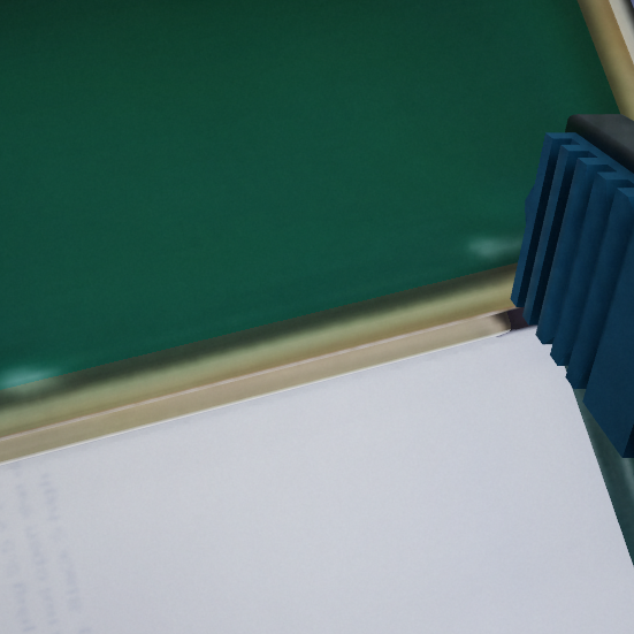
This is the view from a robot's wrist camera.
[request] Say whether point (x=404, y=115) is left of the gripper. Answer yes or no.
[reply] no
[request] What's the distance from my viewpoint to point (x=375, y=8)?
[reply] 26.0 centimetres
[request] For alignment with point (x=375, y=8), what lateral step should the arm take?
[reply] right by 5.9 centimetres
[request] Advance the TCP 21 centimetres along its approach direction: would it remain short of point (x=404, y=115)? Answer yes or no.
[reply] no
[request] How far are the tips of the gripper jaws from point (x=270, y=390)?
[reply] 16.3 centimetres
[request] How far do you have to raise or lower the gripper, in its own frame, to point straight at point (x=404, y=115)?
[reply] down by 3.7 centimetres
